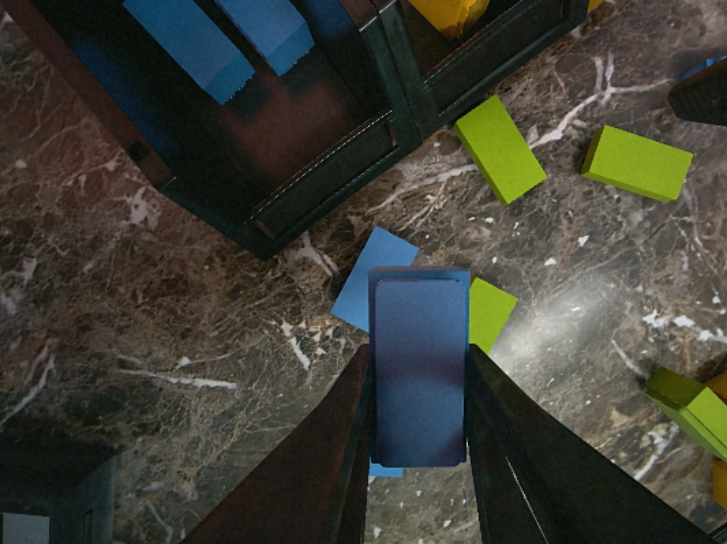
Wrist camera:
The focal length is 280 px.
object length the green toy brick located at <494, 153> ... 6.3 cm
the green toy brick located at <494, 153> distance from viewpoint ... 18.2 cm
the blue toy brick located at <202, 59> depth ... 16.3 cm
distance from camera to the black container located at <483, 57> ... 15.4 cm
